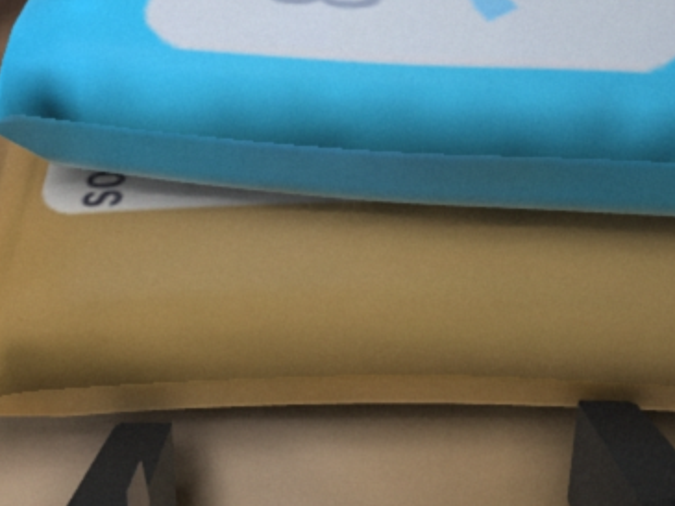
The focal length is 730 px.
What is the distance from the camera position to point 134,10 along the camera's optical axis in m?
0.07

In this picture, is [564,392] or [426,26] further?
[564,392]

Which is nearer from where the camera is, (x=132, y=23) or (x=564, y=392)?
(x=132, y=23)

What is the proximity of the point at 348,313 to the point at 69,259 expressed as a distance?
31 millimetres

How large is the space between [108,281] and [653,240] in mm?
61

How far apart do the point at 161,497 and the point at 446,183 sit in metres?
0.05

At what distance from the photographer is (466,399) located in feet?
0.32

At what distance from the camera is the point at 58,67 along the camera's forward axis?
0.07 metres

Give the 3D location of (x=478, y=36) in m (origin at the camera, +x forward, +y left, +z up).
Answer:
(0.068, -0.013, 0.020)

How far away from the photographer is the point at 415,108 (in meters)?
0.07

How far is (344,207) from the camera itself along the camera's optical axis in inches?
3.29

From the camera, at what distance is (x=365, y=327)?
81mm

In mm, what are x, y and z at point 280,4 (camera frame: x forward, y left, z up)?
(70, 6, 24)

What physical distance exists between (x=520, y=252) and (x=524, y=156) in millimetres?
16

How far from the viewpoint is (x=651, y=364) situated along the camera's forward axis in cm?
8.3

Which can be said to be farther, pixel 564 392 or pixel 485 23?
pixel 564 392

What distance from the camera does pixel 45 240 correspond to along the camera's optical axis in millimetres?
82
